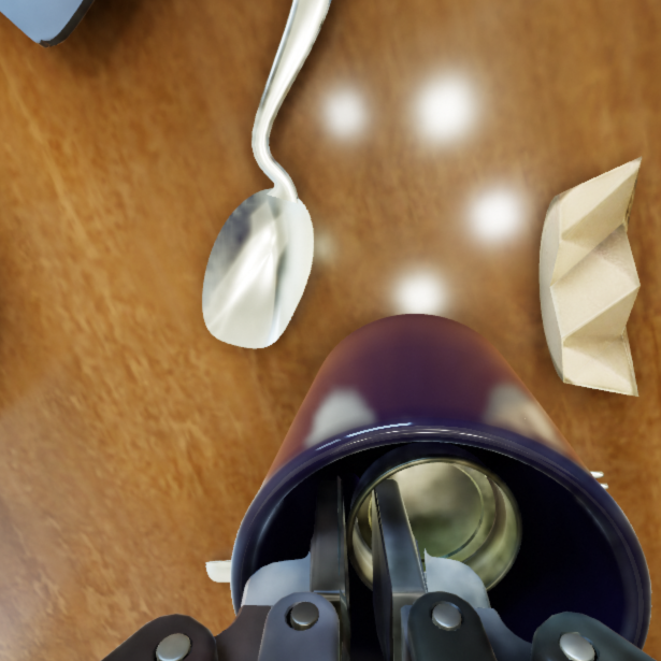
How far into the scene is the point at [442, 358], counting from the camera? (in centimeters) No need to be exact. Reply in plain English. Its depth is about 11 cm.
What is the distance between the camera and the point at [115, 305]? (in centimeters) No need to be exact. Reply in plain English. Maybe 19 cm.
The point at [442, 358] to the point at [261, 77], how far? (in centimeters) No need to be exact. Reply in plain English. Around 12 cm, point to point.
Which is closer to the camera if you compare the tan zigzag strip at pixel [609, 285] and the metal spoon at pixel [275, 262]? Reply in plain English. It looks like the tan zigzag strip is nearer.
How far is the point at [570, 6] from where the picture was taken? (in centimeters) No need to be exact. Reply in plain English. Depth: 14 cm.
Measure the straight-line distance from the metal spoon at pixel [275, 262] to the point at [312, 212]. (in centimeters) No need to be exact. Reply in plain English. Estimated: 2 cm.
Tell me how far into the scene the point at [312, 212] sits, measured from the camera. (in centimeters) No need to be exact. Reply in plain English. The camera is 16 cm from the point at [312, 212].
